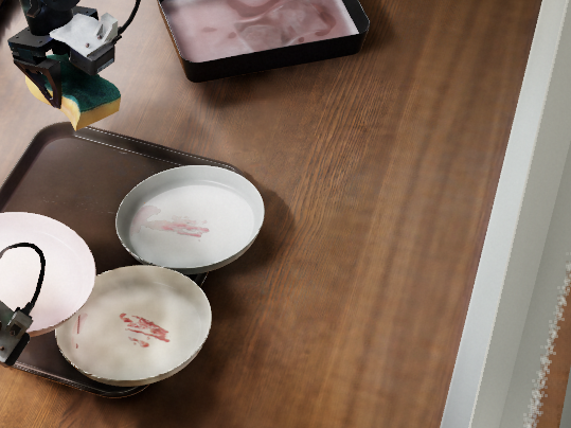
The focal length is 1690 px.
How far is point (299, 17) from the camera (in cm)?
236.3
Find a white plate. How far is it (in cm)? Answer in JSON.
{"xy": [136, 307], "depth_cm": 201.9}
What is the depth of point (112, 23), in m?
2.004
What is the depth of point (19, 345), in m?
1.798
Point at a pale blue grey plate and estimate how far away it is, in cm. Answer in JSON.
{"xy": [186, 231], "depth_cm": 209.6}
